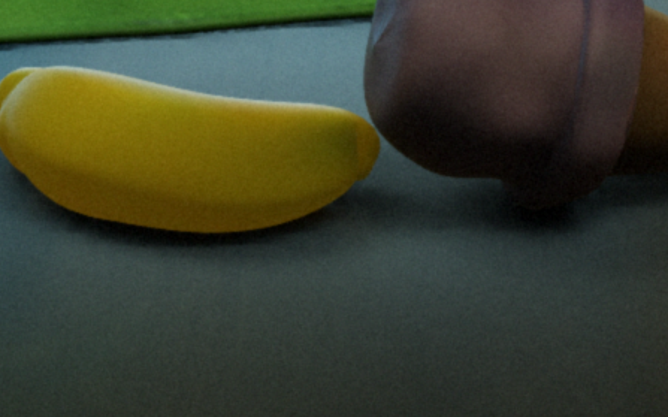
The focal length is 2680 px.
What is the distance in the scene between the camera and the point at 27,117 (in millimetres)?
420

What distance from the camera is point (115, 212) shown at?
0.42m

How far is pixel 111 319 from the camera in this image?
1.289 ft

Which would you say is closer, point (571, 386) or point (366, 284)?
point (571, 386)

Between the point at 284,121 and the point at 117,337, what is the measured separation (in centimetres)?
4.5

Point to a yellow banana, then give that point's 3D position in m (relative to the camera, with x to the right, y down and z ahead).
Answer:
(111,157), at (-0.034, -0.008, 0.409)

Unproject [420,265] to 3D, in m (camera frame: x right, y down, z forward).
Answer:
(0.013, 0.009, 0.405)

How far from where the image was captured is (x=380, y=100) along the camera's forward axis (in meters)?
0.41

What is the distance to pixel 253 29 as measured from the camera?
1.608ft

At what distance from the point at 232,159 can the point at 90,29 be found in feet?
0.29

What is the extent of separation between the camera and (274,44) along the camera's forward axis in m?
0.48

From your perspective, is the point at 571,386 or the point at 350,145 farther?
the point at 350,145

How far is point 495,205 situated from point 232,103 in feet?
0.15

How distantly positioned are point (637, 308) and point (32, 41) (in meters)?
0.14

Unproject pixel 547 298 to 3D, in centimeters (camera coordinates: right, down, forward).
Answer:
(3.1, 1.3, 39.5)

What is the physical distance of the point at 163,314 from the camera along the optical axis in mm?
394

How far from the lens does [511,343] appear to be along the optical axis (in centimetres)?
38.3

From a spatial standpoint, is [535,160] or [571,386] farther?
[535,160]
